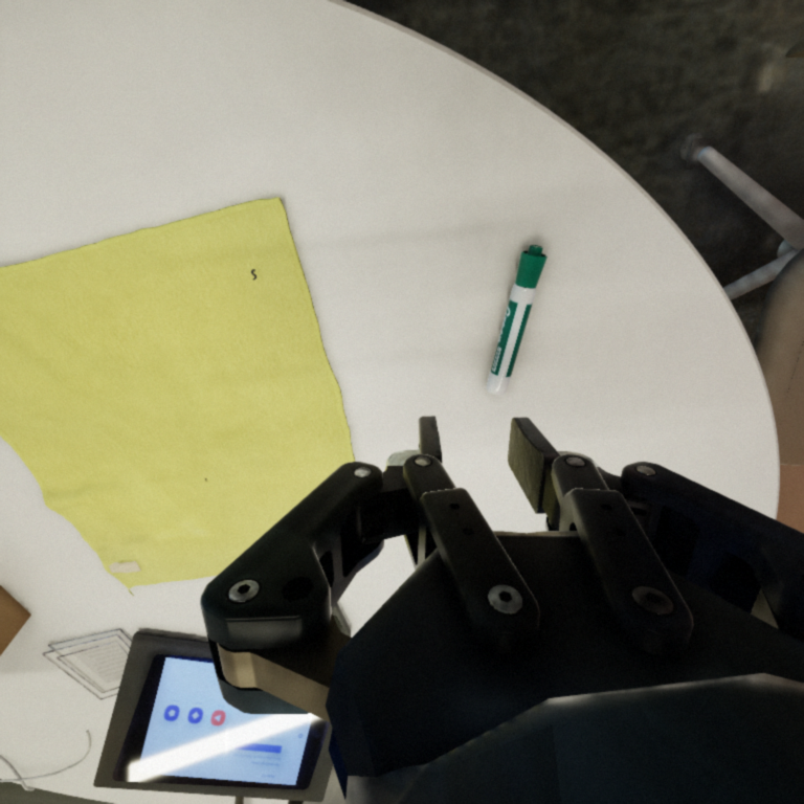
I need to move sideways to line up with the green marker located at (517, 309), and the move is 60 mm to the right.
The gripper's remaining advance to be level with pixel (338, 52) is 147 mm.
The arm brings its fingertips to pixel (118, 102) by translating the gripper 203 mm to the left, 160 mm up and 149 mm forward.
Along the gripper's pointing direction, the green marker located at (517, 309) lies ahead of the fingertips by 159 mm.
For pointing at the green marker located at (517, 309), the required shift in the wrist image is up.
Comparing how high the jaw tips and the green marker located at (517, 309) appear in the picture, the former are lower.
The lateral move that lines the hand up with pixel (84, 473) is 336 mm to the left.
